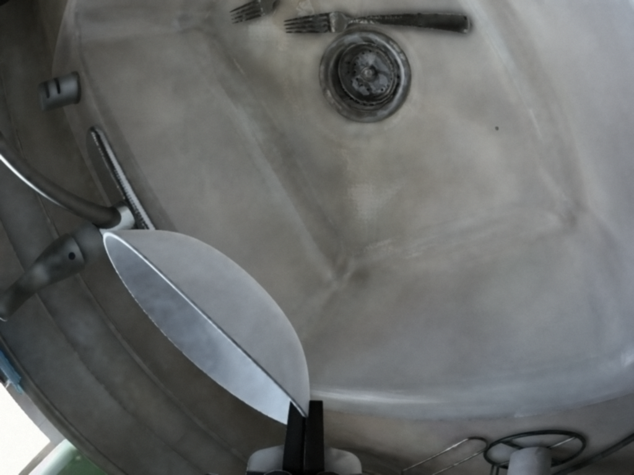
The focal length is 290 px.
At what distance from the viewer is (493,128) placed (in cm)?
25.0

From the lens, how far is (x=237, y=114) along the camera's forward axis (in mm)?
370

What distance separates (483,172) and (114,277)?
0.498 metres

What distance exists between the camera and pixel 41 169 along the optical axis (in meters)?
0.282

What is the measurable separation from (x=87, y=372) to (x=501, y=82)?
0.600m

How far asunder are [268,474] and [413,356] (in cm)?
21.8

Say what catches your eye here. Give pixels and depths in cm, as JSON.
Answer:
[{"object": "air gap cap", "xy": [52, 95], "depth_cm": 21.4}, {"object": "wire paper towel holder", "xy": [563, 432], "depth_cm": 16.1}, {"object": "faucet", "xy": [68, 254], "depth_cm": 20.7}, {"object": "large fork", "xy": [447, 23], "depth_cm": 21.4}, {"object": "round dish", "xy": [228, 306], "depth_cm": 8.4}, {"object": "tap spout", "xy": [49, 187], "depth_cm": 16.0}]

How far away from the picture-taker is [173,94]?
1.024 feet

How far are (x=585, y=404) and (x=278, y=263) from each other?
0.368 meters

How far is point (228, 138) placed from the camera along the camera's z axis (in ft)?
1.180

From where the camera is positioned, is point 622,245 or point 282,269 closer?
point 622,245

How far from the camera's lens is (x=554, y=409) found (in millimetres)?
142

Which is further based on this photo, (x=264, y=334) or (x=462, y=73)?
(x=462, y=73)

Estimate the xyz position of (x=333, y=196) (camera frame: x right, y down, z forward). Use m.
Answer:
(0.022, -0.055, 0.389)

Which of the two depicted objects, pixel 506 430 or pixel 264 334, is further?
pixel 506 430

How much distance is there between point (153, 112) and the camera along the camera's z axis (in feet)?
0.952

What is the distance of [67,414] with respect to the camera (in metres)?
0.227

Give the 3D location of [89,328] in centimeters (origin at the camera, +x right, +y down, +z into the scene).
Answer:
(-32.5, 13.0, 31.1)
